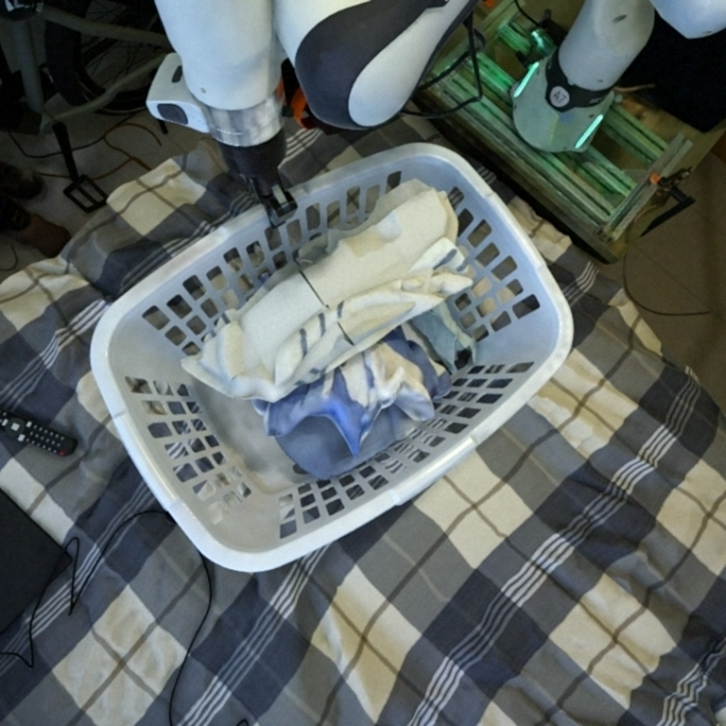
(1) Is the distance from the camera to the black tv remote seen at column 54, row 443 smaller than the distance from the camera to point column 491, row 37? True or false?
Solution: true
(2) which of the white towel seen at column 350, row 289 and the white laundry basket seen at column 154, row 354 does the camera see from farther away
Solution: the white laundry basket
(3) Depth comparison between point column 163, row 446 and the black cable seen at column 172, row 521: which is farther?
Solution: the black cable seen at column 172, row 521
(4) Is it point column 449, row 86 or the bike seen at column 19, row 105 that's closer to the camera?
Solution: point column 449, row 86
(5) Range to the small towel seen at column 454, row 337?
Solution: approximately 82.1 cm
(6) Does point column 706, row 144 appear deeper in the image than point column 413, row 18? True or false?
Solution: true
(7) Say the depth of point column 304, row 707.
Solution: approximately 74.4 cm
